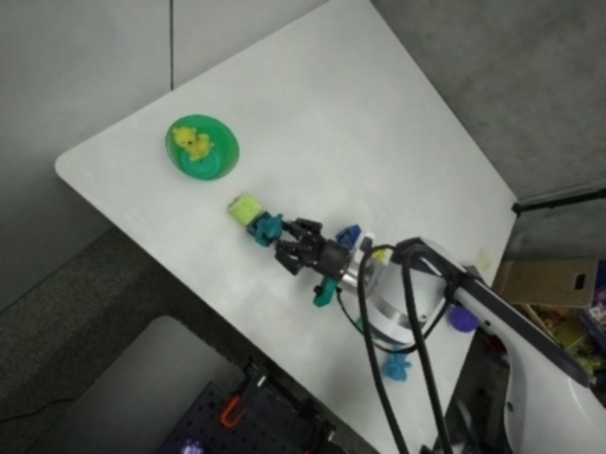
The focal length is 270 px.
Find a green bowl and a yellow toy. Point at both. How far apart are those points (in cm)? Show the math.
Green bowl: at (220, 153), depth ≈ 66.5 cm
Yellow toy: at (187, 137), depth ≈ 57.7 cm
Offset in the image plane ≈ 4.6 cm
Depth offset = 66.5 − 57.7 = 8.8 cm
Total distance = √(offset in the image plane² + depth offset²) = √(4.6² + 8.8²) = 9.9 cm
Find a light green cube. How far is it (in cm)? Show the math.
Location: (246, 208)
Edges: (236, 201), (253, 217)
Span in the image = √((253 − 236)² + (217 − 201)²) = 23 px
Physical span ≈ 5.3 cm
Distance from the camera = focal length × physical span ÷ span in the image = 270 × 5.3 ÷ 23 = 62.2 cm
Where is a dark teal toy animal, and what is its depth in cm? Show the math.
Location: (276, 224)
Edges: (256, 229), (281, 231)
Span in the image = √((281 − 256)² + (231 − 229)²) = 25 px
Physical span ≈ 5.2 cm
Distance from the camera = focal length × physical span ÷ span in the image = 270 × 5.2 ÷ 25 = 56.2 cm
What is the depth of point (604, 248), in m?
1.299
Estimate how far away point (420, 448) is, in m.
0.768
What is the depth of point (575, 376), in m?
0.283
